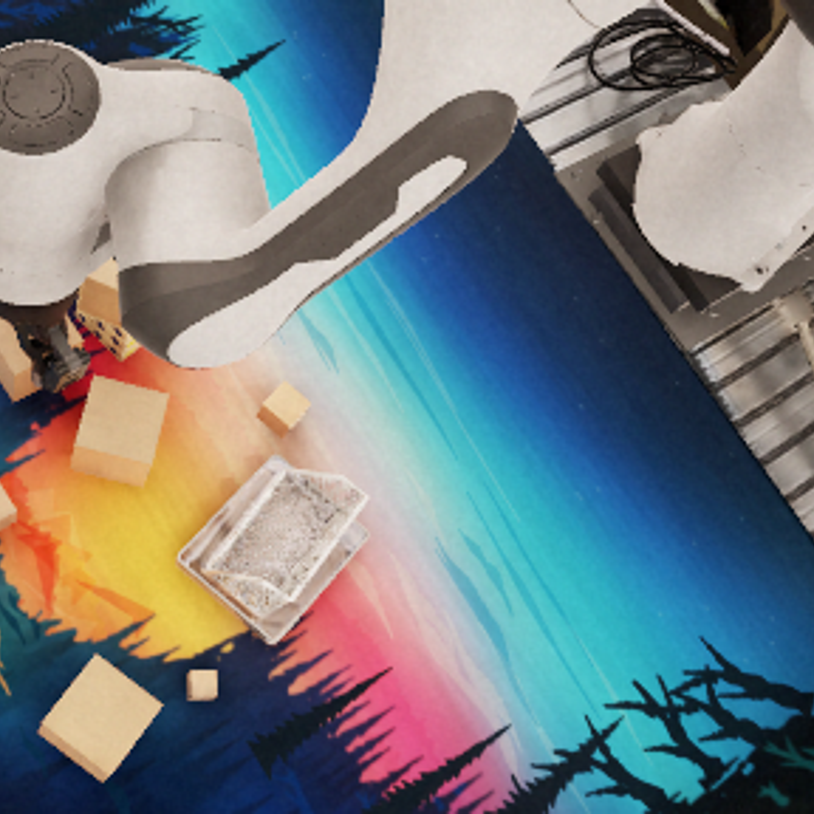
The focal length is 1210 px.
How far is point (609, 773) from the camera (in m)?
0.98
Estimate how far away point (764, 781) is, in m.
1.01
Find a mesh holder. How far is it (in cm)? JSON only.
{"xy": [252, 597], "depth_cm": 92.2}
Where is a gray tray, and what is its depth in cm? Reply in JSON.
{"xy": [357, 532], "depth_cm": 98.7}
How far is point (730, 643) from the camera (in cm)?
105.6
